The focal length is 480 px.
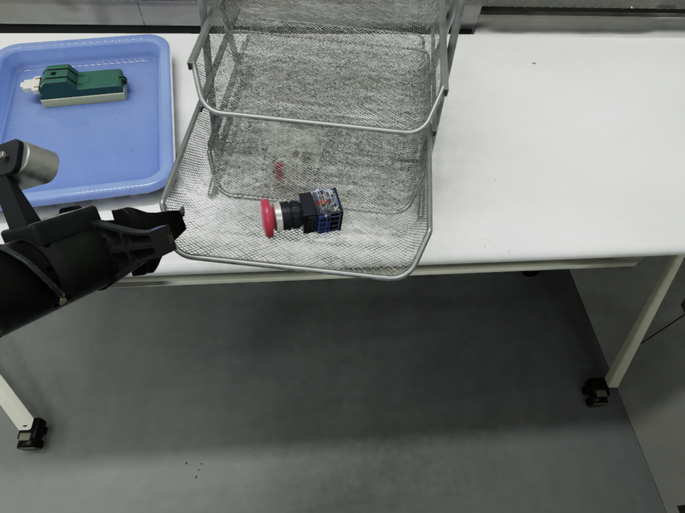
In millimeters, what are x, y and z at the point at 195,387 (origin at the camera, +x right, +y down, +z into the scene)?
(-393, 352, 1285)

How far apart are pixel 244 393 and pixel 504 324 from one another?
778mm

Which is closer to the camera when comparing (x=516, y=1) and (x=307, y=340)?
(x=516, y=1)

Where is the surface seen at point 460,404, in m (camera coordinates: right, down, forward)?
(0.319, 0.400, 1.298)

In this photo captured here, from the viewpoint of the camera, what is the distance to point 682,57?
88.0cm

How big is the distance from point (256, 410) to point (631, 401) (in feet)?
3.285

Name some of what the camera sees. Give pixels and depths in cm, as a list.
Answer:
- green electrical component (50, 89): 69.6 cm
- silver mesh rack (445, 55): 52.5 cm

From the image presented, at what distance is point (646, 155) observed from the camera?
2.411 feet

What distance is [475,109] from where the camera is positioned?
77.2 centimetres

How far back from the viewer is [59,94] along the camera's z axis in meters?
0.705

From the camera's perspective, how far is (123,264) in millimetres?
374

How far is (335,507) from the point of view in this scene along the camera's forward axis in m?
1.149

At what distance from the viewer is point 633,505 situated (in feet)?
3.888

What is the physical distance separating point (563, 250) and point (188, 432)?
3.319ft

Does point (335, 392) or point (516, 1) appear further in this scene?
point (335, 392)

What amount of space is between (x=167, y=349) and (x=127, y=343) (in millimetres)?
112

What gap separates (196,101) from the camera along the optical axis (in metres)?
0.748

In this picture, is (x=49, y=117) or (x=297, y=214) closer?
(x=297, y=214)
